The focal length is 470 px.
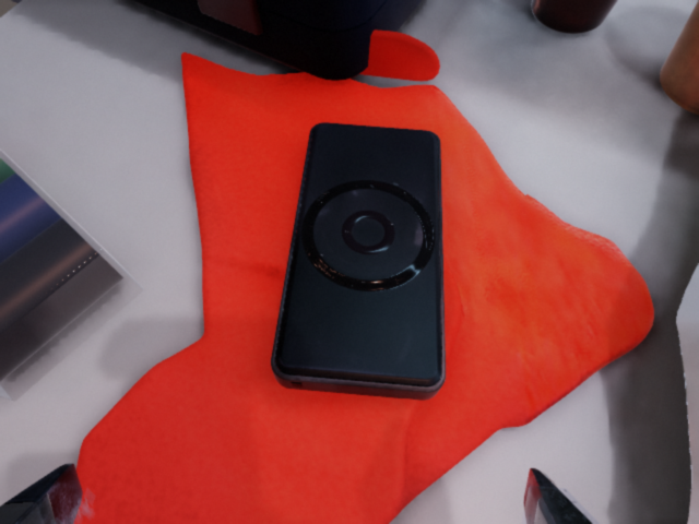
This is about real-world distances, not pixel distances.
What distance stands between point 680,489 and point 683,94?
0.22 metres

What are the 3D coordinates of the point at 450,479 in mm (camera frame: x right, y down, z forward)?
(41, 89, 193)

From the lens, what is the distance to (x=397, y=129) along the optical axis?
0.25 m

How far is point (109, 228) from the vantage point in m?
0.25

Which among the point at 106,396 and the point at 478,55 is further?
the point at 478,55

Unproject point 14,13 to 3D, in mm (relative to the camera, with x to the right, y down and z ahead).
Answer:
(-238, -176, 336)

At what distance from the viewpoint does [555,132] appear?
0.28 m

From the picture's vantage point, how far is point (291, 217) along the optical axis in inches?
9.45

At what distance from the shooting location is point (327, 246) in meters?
0.21

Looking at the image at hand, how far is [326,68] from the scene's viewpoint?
27.5cm

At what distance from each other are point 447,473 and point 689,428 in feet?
0.29

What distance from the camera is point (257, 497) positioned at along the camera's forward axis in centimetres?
18.5

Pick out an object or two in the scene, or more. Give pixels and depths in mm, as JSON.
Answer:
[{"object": "black power bank", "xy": [374, 285], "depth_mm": 204}]

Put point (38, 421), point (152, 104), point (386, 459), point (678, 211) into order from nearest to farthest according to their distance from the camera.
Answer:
1. point (386, 459)
2. point (38, 421)
3. point (678, 211)
4. point (152, 104)

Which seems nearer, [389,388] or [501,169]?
[389,388]

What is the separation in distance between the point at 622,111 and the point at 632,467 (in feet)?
0.66

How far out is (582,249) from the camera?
0.765 feet

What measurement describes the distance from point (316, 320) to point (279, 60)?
7.20 inches
